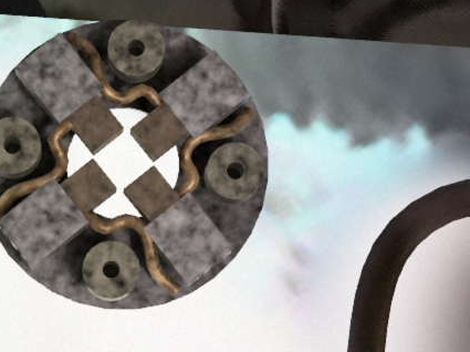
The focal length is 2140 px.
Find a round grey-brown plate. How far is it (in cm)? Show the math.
Pixel: (56, 105)
Edge pixels: (122, 19), (122, 309)
Size in pixels = 309 − 19 = 290 px
Actual size ≈ 6.1 cm
Distance from the camera = focal length × actual size / size in pixels = 2140 × 6.1 / 290 = 45.0 cm
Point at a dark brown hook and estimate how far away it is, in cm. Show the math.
Pixel: (385, 280)
Edge pixels: (347, 347), (450, 183)
Size in pixels = √((450 − 347)² + (347 − 183)²) = 194 px
Actual size ≈ 4.1 cm
Distance from the camera = focal length × actual size / size in pixels = 2140 × 4.1 / 194 = 45.2 cm
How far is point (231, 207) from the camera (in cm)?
45.3
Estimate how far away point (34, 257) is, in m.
0.44
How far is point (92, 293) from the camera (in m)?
0.45
